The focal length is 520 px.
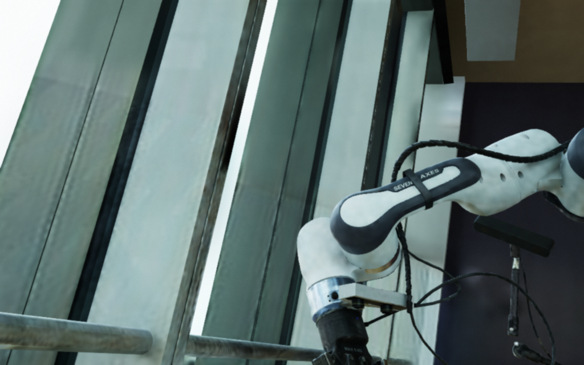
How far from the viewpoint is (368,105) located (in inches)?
77.26

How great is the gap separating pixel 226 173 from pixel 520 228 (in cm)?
70.0

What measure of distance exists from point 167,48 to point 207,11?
10.3 centimetres

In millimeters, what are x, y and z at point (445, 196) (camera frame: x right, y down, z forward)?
(244, 22, 829)

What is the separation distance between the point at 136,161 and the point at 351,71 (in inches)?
50.30

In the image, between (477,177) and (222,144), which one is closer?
(477,177)

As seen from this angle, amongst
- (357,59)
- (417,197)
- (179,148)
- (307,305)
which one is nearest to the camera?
(417,197)

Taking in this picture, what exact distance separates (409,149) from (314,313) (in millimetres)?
306

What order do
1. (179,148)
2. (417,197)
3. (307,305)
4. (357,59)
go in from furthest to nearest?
(357,59) > (307,305) > (179,148) > (417,197)

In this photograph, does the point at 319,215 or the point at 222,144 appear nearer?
the point at 222,144

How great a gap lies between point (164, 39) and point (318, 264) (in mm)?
524

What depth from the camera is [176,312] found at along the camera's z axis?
82.0 centimetres

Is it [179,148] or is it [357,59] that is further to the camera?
[357,59]

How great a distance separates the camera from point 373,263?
0.856 meters

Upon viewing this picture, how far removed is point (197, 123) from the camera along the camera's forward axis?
3.001ft

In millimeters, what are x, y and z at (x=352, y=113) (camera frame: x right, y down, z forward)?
(230, -262, 1974)

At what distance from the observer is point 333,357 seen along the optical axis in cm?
77.3

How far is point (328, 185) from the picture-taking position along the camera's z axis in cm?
191.1

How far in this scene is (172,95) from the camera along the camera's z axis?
0.954 metres

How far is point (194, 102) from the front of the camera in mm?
931

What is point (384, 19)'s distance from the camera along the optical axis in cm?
206.1

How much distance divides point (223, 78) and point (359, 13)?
4.405ft

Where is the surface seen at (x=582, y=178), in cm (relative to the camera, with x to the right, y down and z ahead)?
(45.6, -0.6, 81.8)
